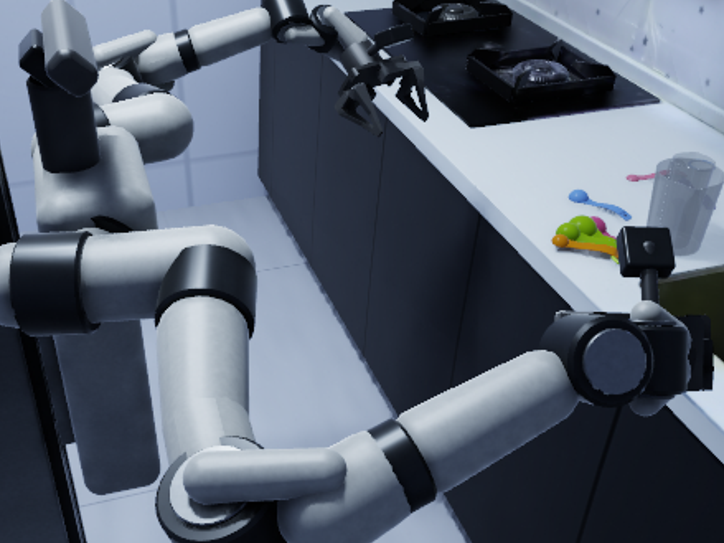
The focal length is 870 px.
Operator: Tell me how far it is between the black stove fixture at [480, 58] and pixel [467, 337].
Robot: 0.65 metres or so.
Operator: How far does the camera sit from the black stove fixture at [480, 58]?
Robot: I'd say 1.91 metres.
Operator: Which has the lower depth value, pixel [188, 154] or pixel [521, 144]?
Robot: Pixel [521, 144], it seems.
